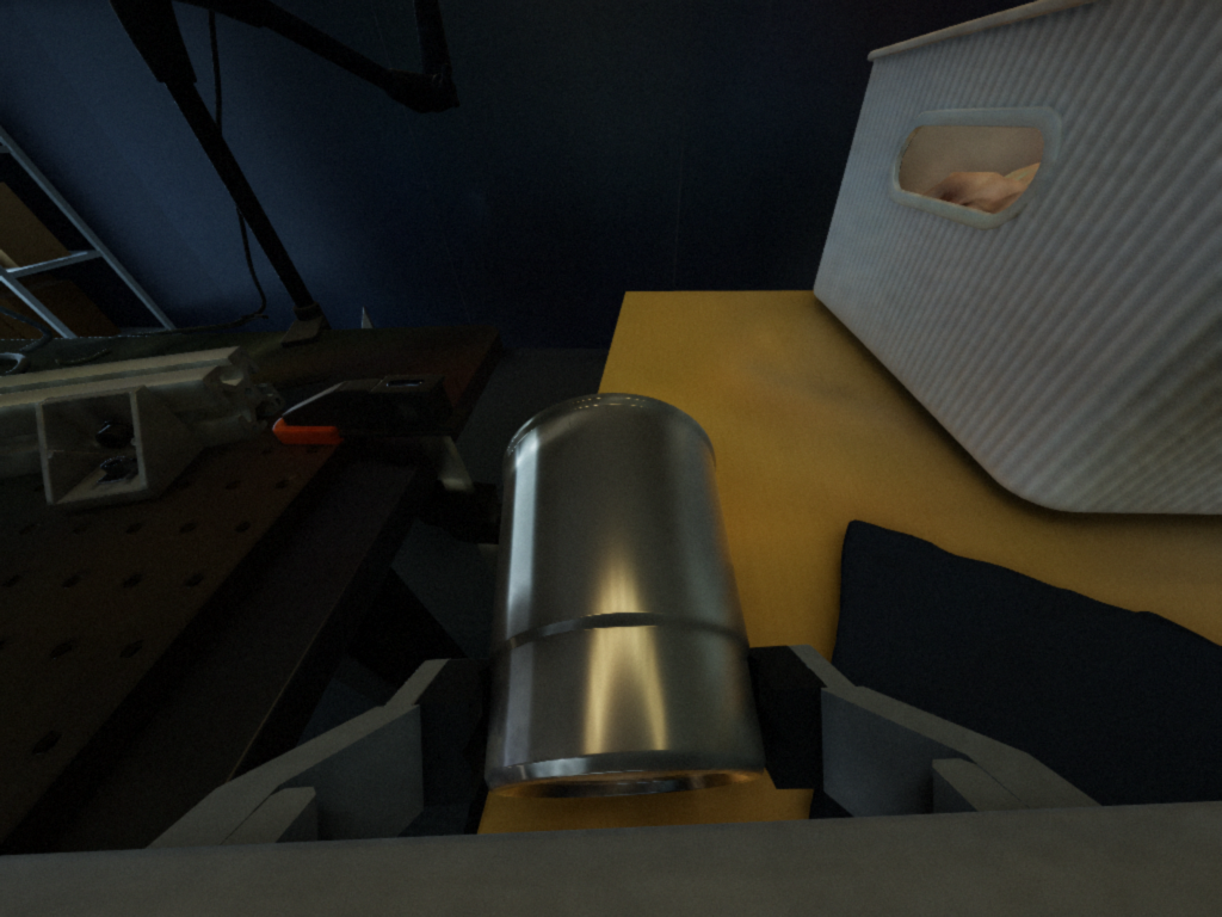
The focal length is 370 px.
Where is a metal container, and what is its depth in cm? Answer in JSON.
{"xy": [608, 672], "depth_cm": 5.4}
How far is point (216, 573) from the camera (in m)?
0.15
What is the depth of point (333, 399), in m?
0.19
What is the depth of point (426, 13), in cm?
32.6
